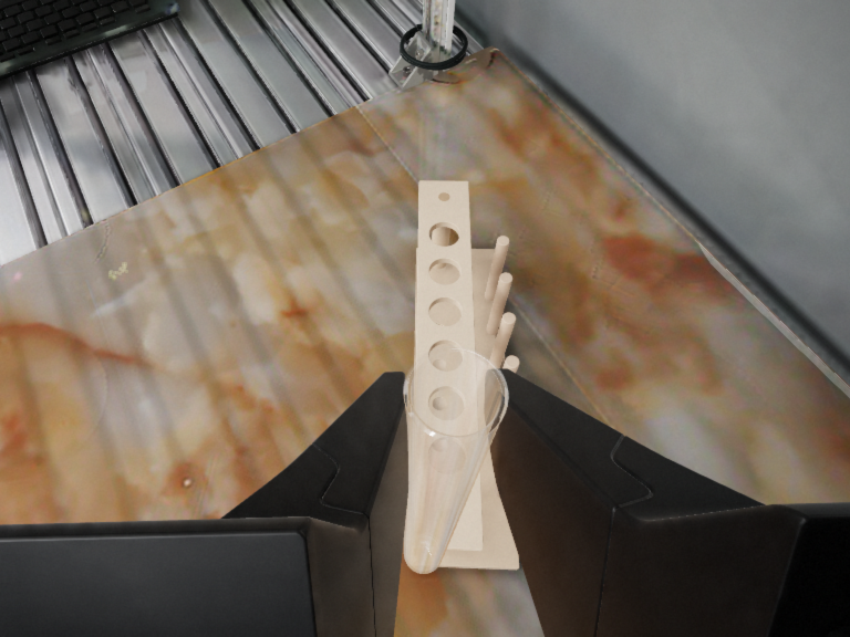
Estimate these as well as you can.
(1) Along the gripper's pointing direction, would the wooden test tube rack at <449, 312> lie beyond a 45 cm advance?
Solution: no
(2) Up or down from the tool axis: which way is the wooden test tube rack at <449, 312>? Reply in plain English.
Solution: In the gripper's frame, the vertical direction toward the wooden test tube rack at <449, 312> is down.
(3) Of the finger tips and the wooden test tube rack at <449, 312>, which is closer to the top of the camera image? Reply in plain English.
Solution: The wooden test tube rack at <449, 312> is nearer the top of the camera image than the finger tips.
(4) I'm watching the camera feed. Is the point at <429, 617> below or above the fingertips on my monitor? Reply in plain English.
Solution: In the picture, the point at <429, 617> is below the fingertips.
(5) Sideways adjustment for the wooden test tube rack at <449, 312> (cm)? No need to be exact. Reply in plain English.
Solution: Compared with the fingertips, the wooden test tube rack at <449, 312> sits off to the side by 4 cm right.
